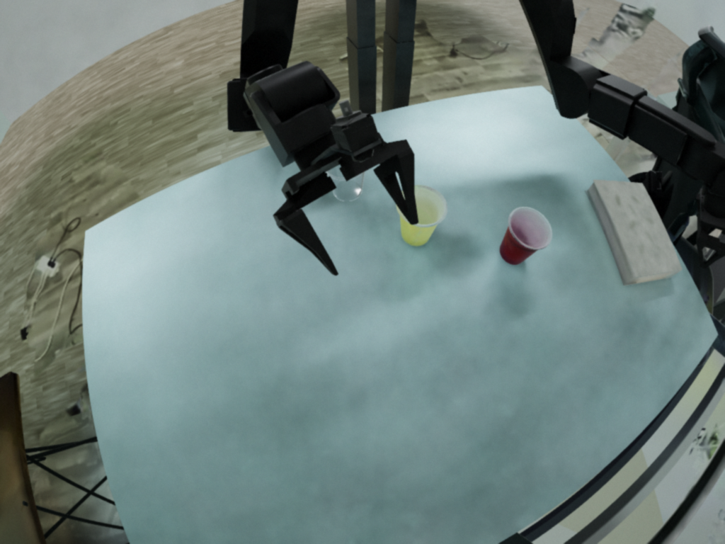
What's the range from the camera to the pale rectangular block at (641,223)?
Approximately 49.7 centimetres.
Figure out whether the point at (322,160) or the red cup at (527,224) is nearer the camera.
The point at (322,160).
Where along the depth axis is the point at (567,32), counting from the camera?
Approximately 41.0 centimetres.
